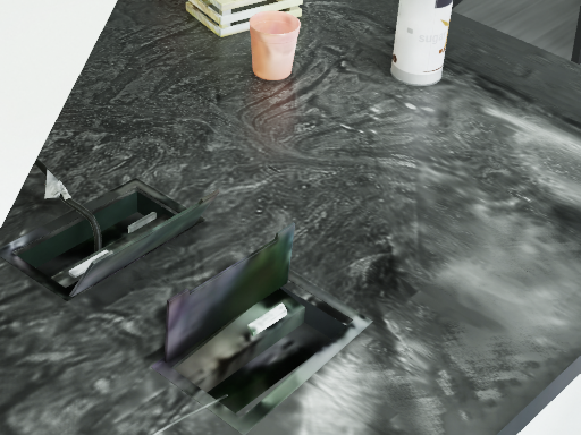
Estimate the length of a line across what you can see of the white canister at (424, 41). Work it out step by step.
True span ~ 7.5 cm
Edges: (395, 38), (445, 44)
Apparent span = sqrt((445 - 395)**2 + (44 - 38)**2) = 50 px
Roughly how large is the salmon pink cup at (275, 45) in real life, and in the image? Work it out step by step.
True span ~ 10.5 cm
Edges: (275, 11), (275, 80)
Apparent span = 80 - 11 = 69 px
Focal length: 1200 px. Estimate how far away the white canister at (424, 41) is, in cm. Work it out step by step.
Distance from the camera = focal length * true span / apparent span = 1200 * 7.5 / 50 = 180.0 cm
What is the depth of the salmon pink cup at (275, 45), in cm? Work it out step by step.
Distance from the camera = focal length * true span / apparent span = 1200 * 10.5 / 69 = 182.6 cm
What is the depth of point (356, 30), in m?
1.930
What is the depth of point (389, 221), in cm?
151.7
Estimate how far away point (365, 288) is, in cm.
140.7
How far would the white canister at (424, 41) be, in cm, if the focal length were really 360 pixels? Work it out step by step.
Distance from the camera = focal length * true span / apparent span = 360 * 7.5 / 50 = 54.0 cm
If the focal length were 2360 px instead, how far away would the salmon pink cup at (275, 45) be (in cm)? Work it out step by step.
Distance from the camera = focal length * true span / apparent span = 2360 * 10.5 / 69 = 359.1 cm
